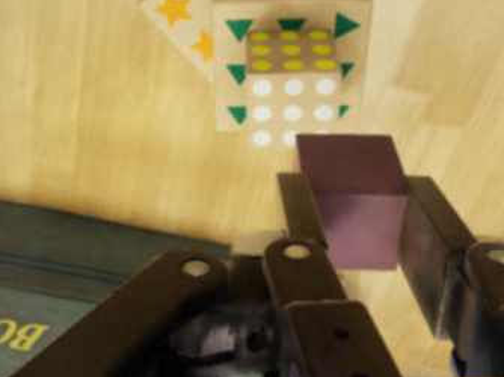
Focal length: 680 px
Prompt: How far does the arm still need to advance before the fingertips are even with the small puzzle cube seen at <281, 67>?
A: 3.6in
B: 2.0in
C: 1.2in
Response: B: 2.0in

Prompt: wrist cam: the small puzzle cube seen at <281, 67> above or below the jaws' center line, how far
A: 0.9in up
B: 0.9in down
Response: A: 0.9in up

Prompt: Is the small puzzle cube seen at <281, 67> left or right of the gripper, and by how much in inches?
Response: 0.6in left

